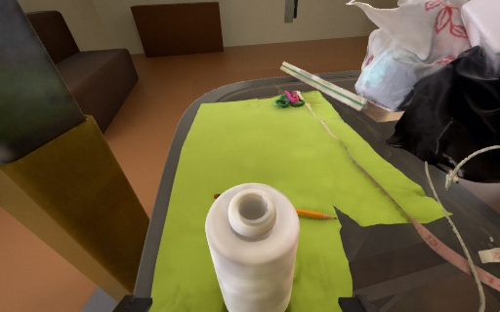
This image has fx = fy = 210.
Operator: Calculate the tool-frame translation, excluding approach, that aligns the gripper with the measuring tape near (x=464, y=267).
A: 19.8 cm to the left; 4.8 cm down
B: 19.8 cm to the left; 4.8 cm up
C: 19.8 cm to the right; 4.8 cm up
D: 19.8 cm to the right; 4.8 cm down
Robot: D: 19.8 cm to the right; 4.8 cm down
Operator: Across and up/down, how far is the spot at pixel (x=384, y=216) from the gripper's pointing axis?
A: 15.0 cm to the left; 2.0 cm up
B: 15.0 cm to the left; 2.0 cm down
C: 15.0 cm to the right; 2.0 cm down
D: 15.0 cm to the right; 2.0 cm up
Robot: C: 15.0 cm to the right; 2.0 cm down
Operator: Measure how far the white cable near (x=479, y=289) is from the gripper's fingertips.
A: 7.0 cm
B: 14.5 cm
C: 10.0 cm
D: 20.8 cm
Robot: D: 20.8 cm
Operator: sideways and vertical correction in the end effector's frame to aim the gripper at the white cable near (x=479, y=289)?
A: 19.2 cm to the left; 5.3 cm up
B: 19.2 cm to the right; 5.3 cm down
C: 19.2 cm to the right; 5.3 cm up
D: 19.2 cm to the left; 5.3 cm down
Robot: B: 19.2 cm to the right; 5.3 cm down
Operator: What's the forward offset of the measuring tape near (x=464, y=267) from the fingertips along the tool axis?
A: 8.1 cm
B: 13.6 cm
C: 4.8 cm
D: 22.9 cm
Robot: A: 8.1 cm
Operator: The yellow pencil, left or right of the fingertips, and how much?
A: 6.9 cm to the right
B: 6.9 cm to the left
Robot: A: 6.9 cm to the right
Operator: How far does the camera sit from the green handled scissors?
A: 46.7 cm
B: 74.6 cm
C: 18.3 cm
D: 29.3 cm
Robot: A: 46.7 cm
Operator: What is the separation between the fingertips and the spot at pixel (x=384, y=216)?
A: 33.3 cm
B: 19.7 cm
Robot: B: 19.7 cm
